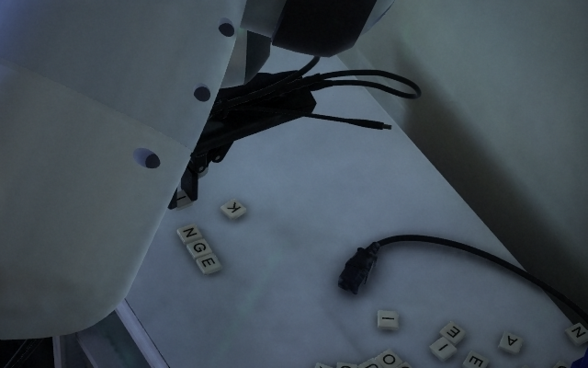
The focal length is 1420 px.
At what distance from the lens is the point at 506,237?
152.1 centimetres

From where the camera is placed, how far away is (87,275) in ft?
1.87

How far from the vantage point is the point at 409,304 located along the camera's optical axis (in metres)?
1.33

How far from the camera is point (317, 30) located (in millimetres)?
674

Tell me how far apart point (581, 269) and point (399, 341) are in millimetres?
228

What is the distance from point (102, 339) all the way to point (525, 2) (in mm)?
633

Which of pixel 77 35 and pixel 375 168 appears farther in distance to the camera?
pixel 375 168

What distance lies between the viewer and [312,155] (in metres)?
1.45

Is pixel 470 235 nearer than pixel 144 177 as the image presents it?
No

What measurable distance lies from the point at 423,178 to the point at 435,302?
0.16 m

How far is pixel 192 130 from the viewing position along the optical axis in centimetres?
59.6

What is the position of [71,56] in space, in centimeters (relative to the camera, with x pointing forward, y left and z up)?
(55.8, 8.7, 5.0)

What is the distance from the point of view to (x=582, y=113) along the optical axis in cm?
133.1

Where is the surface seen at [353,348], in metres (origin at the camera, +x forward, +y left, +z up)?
(1.288, -0.054, -0.148)

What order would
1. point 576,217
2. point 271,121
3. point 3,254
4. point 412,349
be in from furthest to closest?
point 576,217 → point 412,349 → point 271,121 → point 3,254

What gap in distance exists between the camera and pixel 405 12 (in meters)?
1.57

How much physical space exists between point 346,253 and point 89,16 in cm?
82.5
